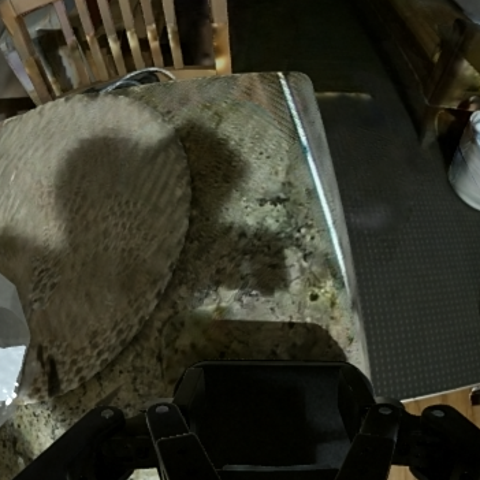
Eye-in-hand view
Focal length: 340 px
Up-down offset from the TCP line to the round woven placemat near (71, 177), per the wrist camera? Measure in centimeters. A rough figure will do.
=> Up by 13 cm.
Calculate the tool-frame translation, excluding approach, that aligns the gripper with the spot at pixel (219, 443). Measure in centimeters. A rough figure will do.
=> Left by 3 cm; down by 5 cm.
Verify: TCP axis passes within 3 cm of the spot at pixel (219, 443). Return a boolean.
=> False
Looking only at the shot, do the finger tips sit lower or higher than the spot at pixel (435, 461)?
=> Higher.
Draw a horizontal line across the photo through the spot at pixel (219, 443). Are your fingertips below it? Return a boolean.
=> False.
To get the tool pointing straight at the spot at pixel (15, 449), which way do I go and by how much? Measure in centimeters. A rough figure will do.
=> Left by 23 cm; down by 12 cm.
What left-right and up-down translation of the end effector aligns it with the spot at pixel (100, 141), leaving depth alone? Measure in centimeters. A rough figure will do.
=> Left by 19 cm; up by 17 cm.
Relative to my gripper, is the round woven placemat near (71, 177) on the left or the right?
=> Left.
